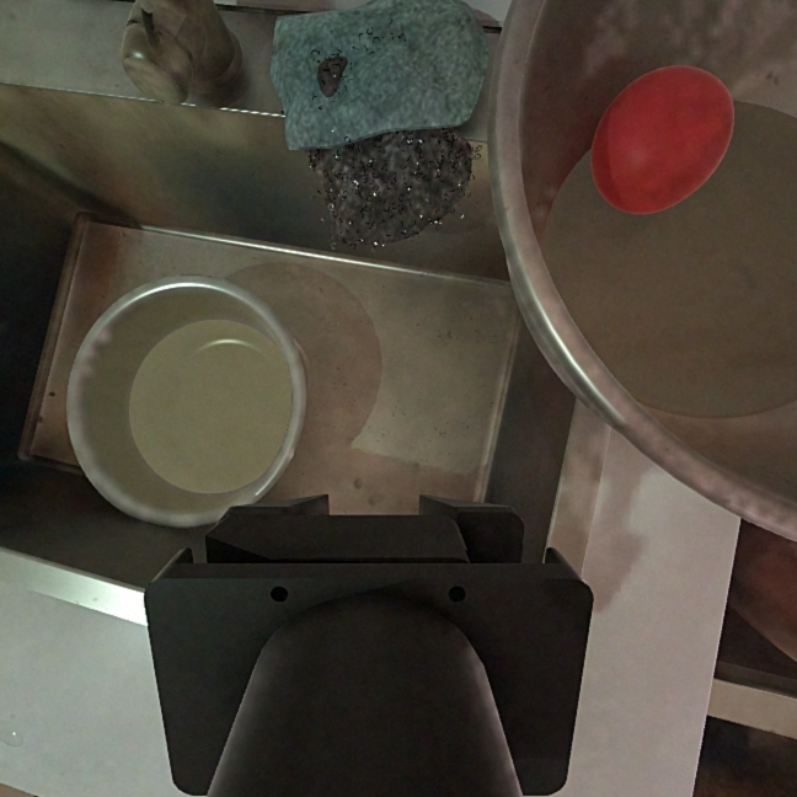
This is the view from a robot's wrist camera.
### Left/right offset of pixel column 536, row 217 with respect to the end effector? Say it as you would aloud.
Right: ten centimetres.

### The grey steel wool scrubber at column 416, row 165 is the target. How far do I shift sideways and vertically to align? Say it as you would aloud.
Right: three centimetres, up: nineteen centimetres.

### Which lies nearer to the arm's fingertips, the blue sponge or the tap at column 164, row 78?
The blue sponge.

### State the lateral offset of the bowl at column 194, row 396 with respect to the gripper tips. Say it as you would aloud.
Left: twenty-one centimetres.

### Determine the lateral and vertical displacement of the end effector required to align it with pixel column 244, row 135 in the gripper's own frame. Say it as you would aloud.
Left: ten centimetres, up: twenty-three centimetres.

